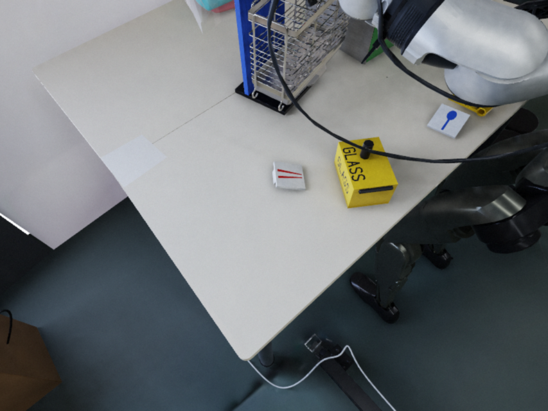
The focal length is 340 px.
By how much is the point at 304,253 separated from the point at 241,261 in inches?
3.65

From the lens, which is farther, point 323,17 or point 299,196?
point 323,17

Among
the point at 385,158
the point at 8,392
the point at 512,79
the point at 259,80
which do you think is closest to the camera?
the point at 512,79

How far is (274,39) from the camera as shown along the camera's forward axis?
56.8 centimetres

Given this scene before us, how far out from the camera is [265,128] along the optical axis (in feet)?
2.061

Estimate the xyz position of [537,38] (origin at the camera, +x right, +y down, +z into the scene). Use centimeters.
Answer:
(21.7, -13.9, 29.4)

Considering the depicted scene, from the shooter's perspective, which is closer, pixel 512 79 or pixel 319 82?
pixel 512 79

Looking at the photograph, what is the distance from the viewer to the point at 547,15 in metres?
0.590

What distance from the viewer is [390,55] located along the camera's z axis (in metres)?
0.348

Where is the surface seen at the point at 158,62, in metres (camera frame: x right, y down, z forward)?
(-0.260, -0.320, 0.740)

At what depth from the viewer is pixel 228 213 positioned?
1.748 ft

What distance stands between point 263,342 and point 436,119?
481mm

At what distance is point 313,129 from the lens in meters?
0.624

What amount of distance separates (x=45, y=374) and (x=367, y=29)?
1.302 metres

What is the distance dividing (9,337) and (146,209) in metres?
0.756

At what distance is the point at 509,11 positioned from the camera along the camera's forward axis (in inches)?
11.79

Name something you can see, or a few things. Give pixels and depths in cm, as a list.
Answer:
- chopstick sign (285, 179): 54.7 cm
- wire basket (308, 67): 55.4 cm
- spoon sign (439, 122): 61.3 cm

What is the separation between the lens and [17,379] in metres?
0.900
